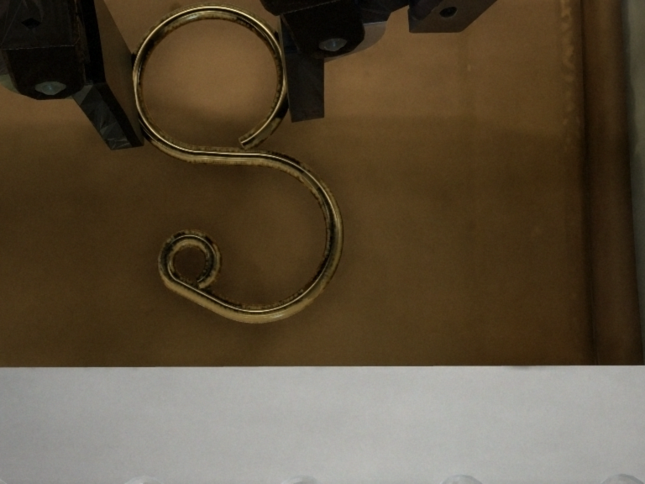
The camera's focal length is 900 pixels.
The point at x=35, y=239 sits 21.6 cm from the camera.
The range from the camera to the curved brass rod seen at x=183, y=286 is 18.3 cm.
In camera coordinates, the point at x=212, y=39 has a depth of 22.5 cm.
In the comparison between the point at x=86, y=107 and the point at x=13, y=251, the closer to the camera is the point at x=86, y=107.
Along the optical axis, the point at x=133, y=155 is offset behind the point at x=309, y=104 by 3.8 cm.
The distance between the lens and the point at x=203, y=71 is 22.4 cm.
